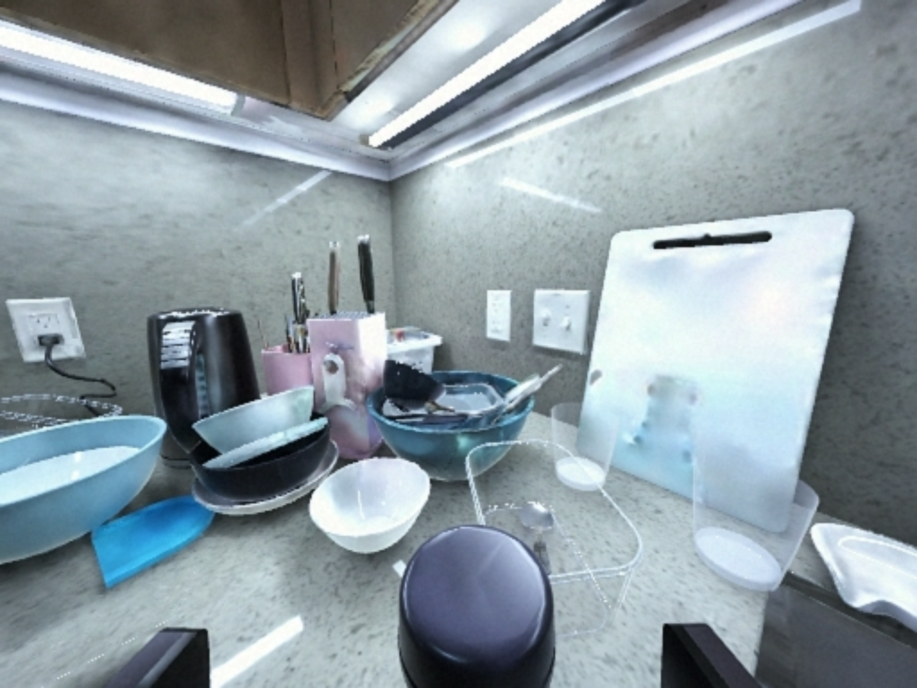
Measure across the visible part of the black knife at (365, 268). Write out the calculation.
Physical span ≈ 12.9 cm
Opposite edges: (362, 234), (371, 313)
Span in the image = √((371 - 362)² + (313 - 234)²) = 80 px
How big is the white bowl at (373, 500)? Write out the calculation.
Physical span ≈ 12.6 cm
Opposite edges: (333, 539), (410, 462)
Span in the image = √((410 - 333)² + (539 - 462)²) = 109 px
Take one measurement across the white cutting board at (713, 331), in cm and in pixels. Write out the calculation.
Physical span ≈ 36.8 cm
Opposite edges: (684, 497), (734, 220)
Span in the image = √((734 - 684)² + (497 - 220)²) = 281 px
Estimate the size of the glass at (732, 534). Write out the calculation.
Physical span ≈ 12.3 cm
Opposite edges: (715, 573), (765, 464)
Span in the image = √((765 - 715)² + (573 - 464)²) = 120 px
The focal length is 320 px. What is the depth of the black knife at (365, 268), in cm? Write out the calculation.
Distance = focal length × physical span / span in the image = 320 × 12.9 / 80 = 51.6 cm
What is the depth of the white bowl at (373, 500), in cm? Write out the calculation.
Distance = focal length × physical span / span in the image = 320 × 12.6 / 109 = 37.0 cm
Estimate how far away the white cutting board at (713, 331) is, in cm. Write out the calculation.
Distance = focal length × physical span / span in the image = 320 × 36.8 / 281 = 41.9 cm
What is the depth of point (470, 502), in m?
0.42
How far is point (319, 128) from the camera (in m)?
0.75
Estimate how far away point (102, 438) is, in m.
0.46
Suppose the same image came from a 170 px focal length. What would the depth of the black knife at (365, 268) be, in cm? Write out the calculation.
Distance = focal length × physical span / span in the image = 170 × 12.9 / 80 = 27.4 cm
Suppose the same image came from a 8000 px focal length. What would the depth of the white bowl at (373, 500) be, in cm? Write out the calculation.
Distance = focal length × physical span / span in the image = 8000 × 12.6 / 109 = 924.8 cm
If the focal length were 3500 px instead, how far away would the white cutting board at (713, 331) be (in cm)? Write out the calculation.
Distance = focal length × physical span / span in the image = 3500 × 36.8 / 281 = 458.4 cm
